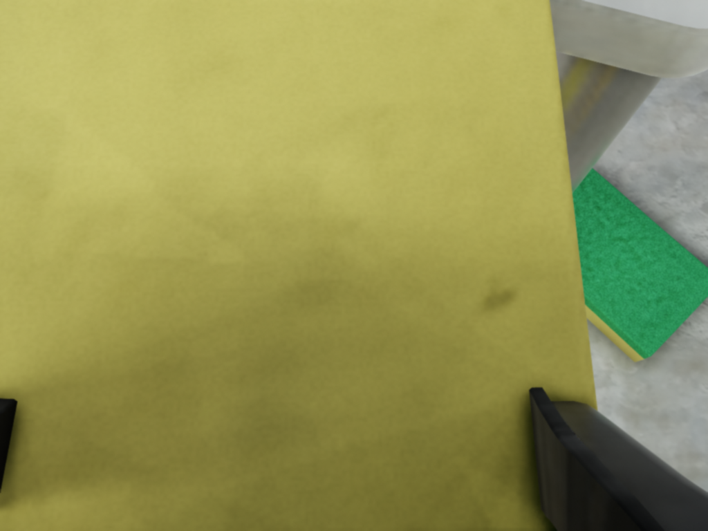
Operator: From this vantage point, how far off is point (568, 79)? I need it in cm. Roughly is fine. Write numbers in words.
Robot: Eighteen centimetres
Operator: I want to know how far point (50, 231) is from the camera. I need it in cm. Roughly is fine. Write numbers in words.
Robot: Nine centimetres
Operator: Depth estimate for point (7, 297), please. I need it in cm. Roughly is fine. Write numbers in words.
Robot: Nine centimetres
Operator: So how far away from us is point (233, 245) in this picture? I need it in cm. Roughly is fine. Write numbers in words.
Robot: Nine centimetres
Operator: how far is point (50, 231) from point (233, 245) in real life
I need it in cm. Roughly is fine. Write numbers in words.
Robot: Two centimetres
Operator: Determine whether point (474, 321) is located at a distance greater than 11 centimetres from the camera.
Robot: No
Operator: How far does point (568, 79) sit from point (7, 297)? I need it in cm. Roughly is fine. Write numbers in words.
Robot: Fourteen centimetres
